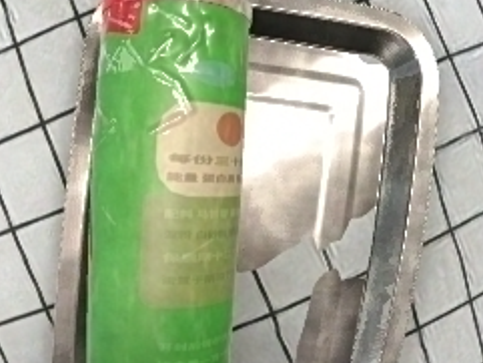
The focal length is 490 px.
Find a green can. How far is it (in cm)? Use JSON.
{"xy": [165, 321], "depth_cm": 18.6}
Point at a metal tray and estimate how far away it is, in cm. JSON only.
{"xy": [299, 93], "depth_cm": 25.3}
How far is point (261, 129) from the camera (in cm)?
25.3
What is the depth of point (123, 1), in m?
0.19
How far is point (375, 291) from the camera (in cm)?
24.7
